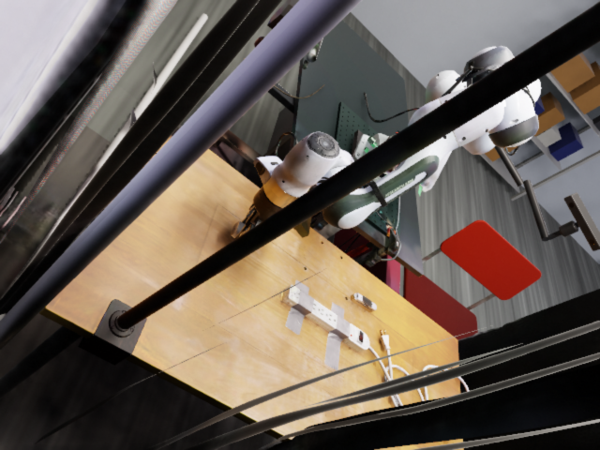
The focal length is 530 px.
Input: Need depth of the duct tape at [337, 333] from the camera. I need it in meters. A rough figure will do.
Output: 1.4
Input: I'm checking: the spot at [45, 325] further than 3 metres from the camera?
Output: no
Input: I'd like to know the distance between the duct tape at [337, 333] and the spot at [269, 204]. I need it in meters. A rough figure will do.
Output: 0.4
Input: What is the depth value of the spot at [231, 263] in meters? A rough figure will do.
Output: 0.8
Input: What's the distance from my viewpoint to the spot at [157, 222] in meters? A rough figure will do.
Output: 1.2
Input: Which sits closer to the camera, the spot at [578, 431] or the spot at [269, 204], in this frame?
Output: spot at [269, 204]
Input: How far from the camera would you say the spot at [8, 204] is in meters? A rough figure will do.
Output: 1.7
